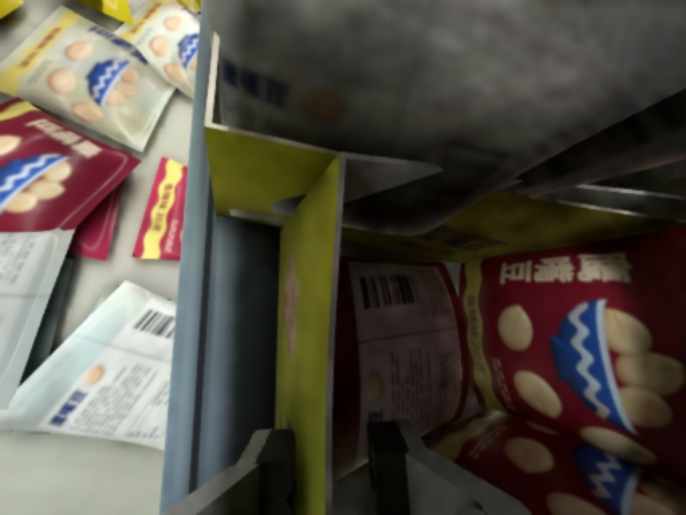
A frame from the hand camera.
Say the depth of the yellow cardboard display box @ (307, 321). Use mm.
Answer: 62 mm.
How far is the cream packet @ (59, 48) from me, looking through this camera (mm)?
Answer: 188 mm.
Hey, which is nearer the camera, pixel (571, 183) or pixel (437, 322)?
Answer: Pixel (571, 183).
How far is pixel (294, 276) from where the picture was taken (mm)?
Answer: 78 mm.
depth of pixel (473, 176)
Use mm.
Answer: 57 mm.
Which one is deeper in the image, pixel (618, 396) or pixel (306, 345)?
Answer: Pixel (618, 396).
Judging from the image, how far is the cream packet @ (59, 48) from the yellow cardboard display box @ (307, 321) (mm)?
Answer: 335 mm.
